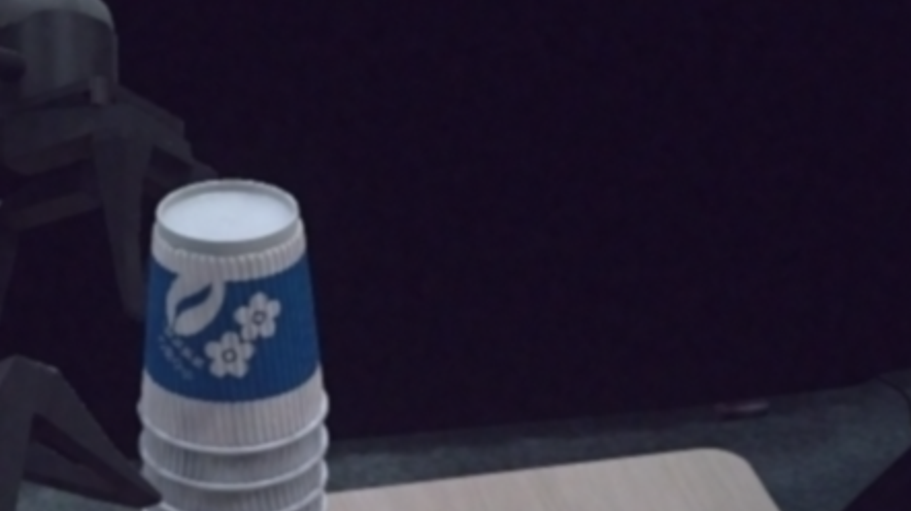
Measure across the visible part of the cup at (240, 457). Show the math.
True size ~ 7.4 cm
Endpoints: (144, 460), (323, 456)
Apparent size = sqrt((323 - 144)**2 + (460 - 456)**2) = 179 px
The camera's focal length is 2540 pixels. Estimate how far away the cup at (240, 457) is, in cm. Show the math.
Depth = focal length * true size / apparent size = 2540 * 7.4 / 179 = 105.0 cm
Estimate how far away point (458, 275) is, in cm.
258.5
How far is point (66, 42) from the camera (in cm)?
113.0
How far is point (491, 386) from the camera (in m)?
2.666
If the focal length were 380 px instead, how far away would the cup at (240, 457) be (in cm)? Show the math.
Depth = focal length * true size / apparent size = 380 * 7.4 / 179 = 15.7 cm
